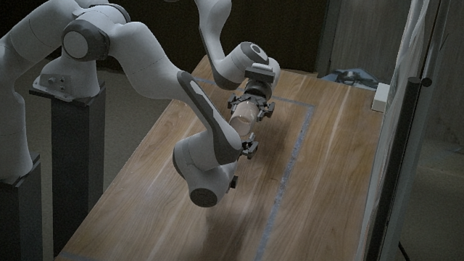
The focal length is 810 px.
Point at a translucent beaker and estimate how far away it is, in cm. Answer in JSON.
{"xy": [249, 112], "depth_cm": 233.9}
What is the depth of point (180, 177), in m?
2.40
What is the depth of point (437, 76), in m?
1.54
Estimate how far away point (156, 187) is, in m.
2.34
